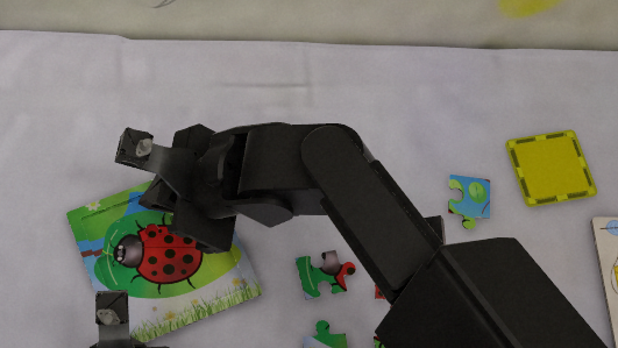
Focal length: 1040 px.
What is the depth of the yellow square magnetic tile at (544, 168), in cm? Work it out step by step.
True span ~ 7.7 cm
Endpoints: (514, 174), (586, 162)
Apparent span = sqrt((586 - 514)**2 + (174 - 162)**2) = 73 px
Distance from the camera = focal length * true span / apparent span = 1040 * 7.7 / 73 = 109.7 cm
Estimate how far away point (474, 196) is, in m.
1.044
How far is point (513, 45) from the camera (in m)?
1.130
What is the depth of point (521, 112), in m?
1.092
